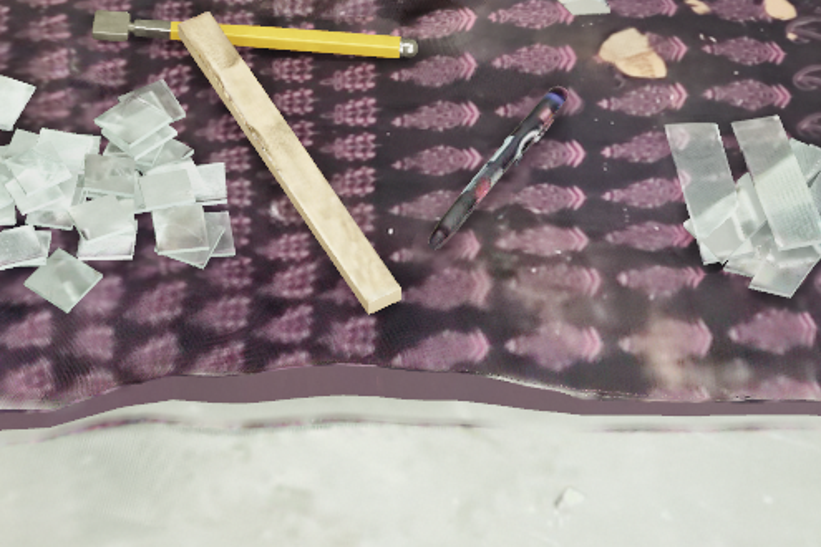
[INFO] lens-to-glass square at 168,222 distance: 1.97 m
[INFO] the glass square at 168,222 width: 0.03 m
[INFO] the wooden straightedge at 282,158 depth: 2.00 m
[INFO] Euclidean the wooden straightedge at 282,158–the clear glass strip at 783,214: 0.26 m
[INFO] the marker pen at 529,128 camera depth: 2.03 m
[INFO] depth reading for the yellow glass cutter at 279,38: 2.07 m
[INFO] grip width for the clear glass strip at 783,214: 0.03 m
